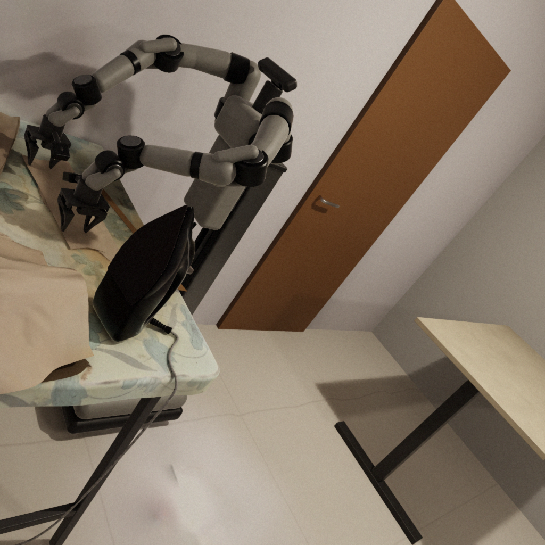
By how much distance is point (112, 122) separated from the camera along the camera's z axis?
65.55 inches

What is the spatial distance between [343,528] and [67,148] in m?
1.970

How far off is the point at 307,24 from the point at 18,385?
165.3 centimetres

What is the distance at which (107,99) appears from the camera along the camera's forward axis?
1.604 metres

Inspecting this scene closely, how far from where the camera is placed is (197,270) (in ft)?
5.666

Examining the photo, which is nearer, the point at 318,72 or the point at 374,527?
the point at 318,72

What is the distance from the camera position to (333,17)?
1.821m

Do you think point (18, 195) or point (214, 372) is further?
point (18, 195)

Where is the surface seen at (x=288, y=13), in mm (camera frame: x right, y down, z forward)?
(61, -974, 1716)

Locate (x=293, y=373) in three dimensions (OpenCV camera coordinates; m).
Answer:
(0.132, 0.639, 2.878)

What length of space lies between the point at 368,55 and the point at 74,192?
1.508 m

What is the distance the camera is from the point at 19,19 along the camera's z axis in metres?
1.331

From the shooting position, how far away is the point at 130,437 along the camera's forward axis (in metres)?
1.188

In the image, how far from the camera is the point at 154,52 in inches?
51.89

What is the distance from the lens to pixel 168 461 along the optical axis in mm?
1885

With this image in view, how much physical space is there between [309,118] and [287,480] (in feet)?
5.562

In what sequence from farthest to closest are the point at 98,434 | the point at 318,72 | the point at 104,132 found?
the point at 318,72
the point at 98,434
the point at 104,132

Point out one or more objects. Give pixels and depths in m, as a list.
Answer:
- grey iron cord (101, 478): 1.084 m
- black iron (156, 259): 0.896 m
